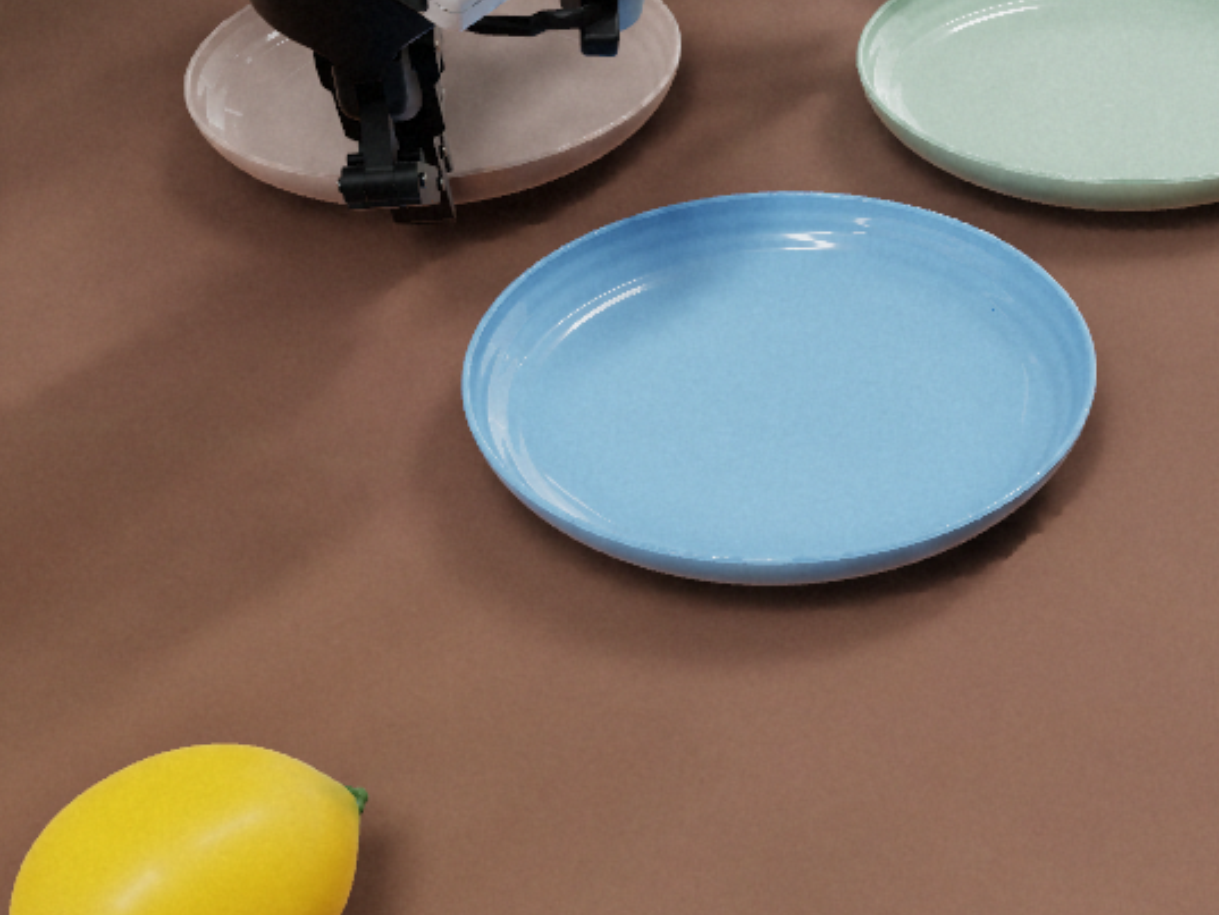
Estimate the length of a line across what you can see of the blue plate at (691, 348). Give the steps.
Real size ≈ 20.1 cm
Edge pixels: (461, 388), (1093, 388)
Apparent size = 1093 - 461 = 632 px
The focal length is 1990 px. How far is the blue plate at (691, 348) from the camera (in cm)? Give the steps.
Depth = focal length × real size / apparent size = 1990 × 20.1 / 632 = 63.3 cm
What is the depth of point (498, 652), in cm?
57.0
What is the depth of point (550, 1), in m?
0.876
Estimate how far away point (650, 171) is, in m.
0.779
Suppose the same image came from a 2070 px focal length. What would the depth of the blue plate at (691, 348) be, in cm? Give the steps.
Depth = focal length × real size / apparent size = 2070 × 20.1 / 632 = 65.8 cm
